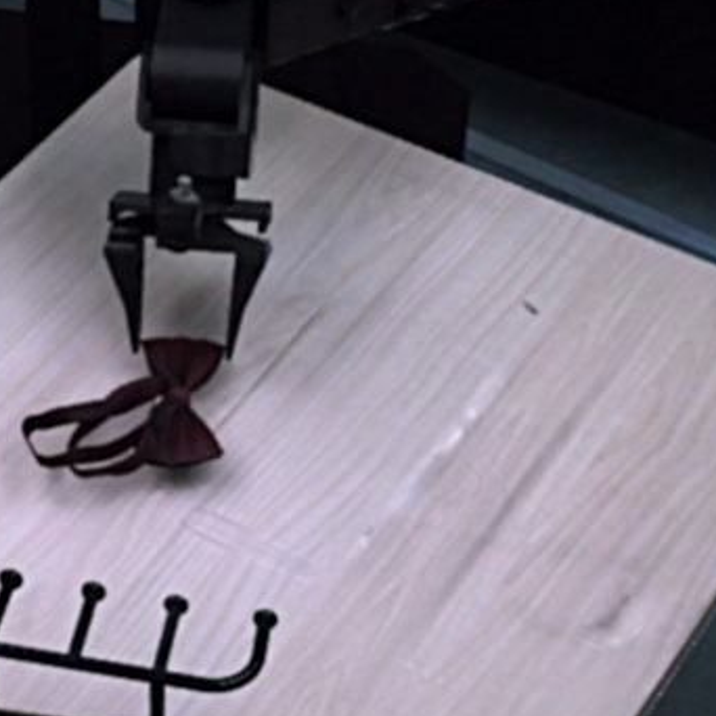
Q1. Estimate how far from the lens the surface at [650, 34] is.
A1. About 9.3 ft

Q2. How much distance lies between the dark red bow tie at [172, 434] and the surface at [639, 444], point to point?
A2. About 1.0 ft

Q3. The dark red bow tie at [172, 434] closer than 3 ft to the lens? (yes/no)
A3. No

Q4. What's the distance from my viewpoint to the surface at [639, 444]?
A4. About 5.9 ft

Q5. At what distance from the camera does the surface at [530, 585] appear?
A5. About 5.6 ft

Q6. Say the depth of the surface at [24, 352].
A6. About 6.1 ft

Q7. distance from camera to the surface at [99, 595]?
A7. About 4.7 ft

